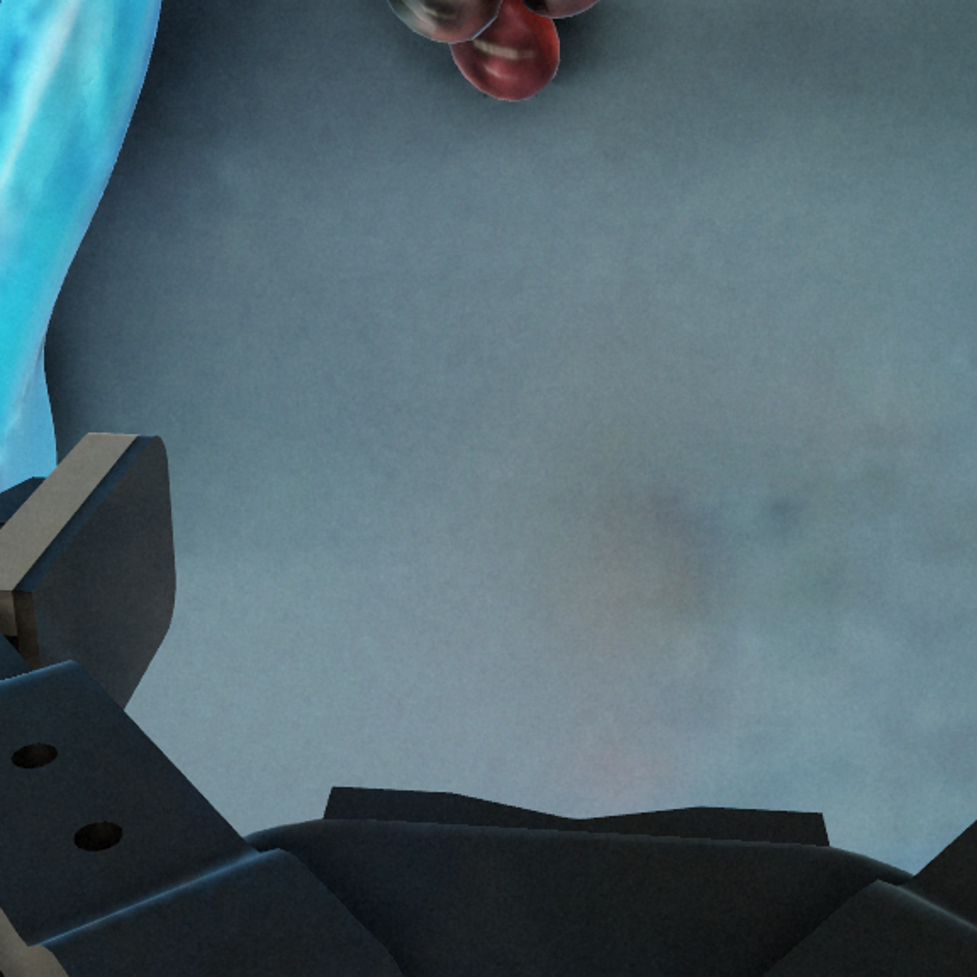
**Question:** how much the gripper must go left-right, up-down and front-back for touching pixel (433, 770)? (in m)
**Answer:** 0.031 metres left; 0.112 metres down; 0.116 metres forward

